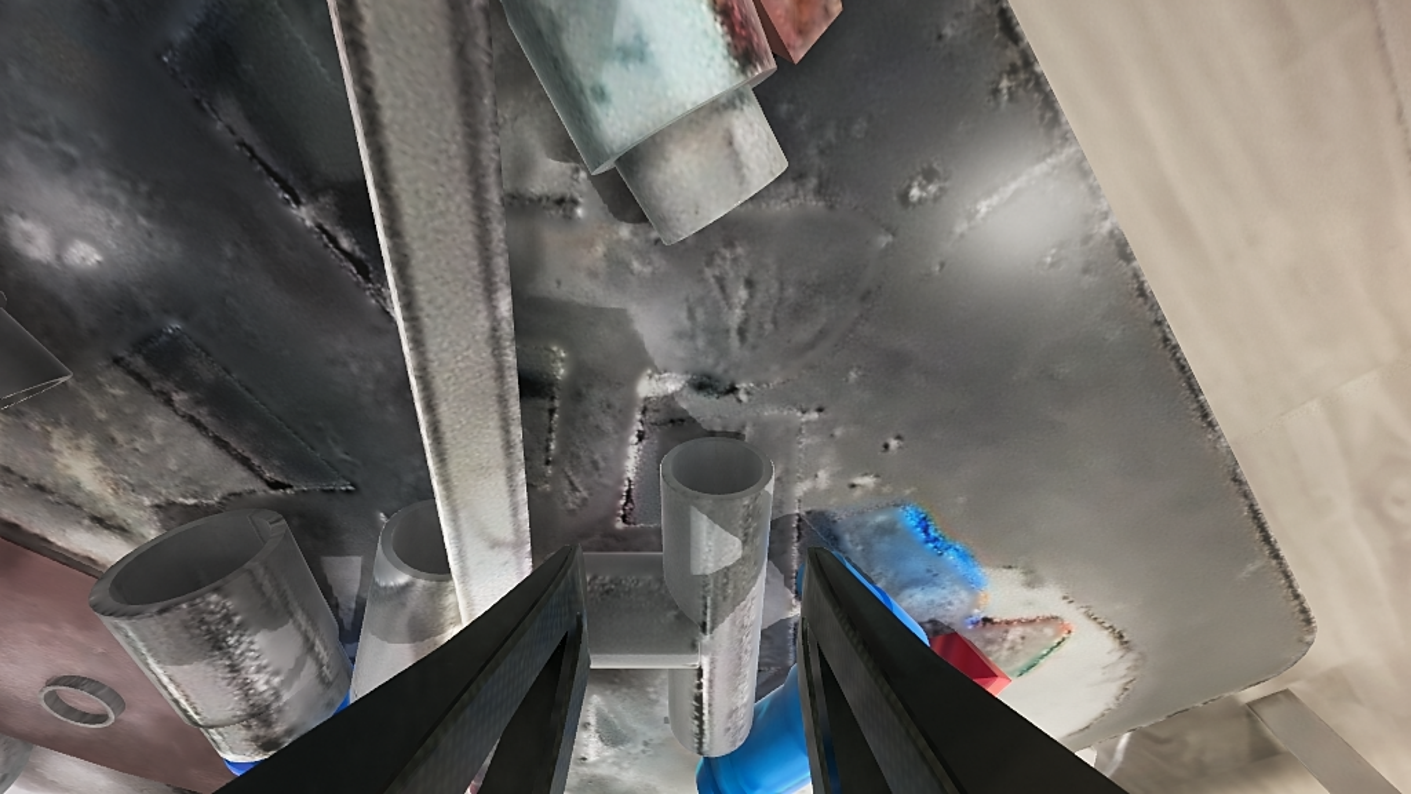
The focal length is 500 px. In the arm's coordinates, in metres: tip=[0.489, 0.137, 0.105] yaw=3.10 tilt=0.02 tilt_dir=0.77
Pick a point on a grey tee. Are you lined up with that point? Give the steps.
Grey tee: pixel (714, 553)
Where the gripper would land: (692, 549)
Gap right in the image: about 0.004 m
Gap up in the image: about 0.000 m
Image right, in the arm's axes = (cos(yaw), sin(yaw)) = (cos(3.10), sin(3.10)) = (-0.999, 0.042)
Image up, in the arm's axes = (-sin(yaw), cos(yaw)) = (-0.042, -0.999)
Move = gap right * image right + gap up * image up = 0.004 * (-0.999, 0.042) + 0.000 * (-0.042, -0.999) = (-0.004, 0.000) m
Goal = tip + move = (0.489, 0.137) + (-0.004, 0.000) = (0.485, 0.137) m
Length of the move = sqrt((-0.004)^2 + 0.000^2) = 0.004 m
Lined up (within 0.02 m)? 0.004 < 0.02, so yes
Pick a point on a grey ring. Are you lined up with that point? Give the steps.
Grey ring: pixel (47, 692)
Where the gripper would land: (692, 549)
Gap right in the image: about -0.200 m
Gap up in the image: about -0.079 m
Image right, in the arm's axes = (cos(yaw), sin(yaw)) = (cos(3.10), sin(3.10)) = (-0.999, 0.042)
Image up, in the arm's axes = (-sin(yaw), cos(yaw)) = (-0.042, -0.999)
Move = gap right * image right + gap up * image up = -0.200 * (-0.999, 0.042) + (-0.079) * (-0.042, -0.999) = (0.203, 0.071) m
Goal = tip + move = (0.489, 0.137) + (0.203, 0.071) = (0.692, 0.208) m
Length of the move = sqrt(0.203^2 + 0.071^2) = 0.215 m
Lined up (within 0.02 m)? 0.215 >= 0.02, so no
